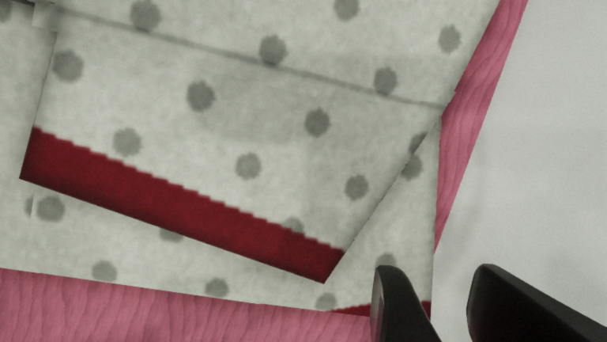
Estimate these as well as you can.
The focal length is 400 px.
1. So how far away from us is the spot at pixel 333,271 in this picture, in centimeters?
About 14.1 cm
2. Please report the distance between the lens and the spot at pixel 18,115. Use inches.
About 4.5 in
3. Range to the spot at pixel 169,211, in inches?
About 4.8 in
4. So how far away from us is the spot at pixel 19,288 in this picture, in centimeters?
About 13.2 cm
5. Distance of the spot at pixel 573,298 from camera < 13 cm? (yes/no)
No
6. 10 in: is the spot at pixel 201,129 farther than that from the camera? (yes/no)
No
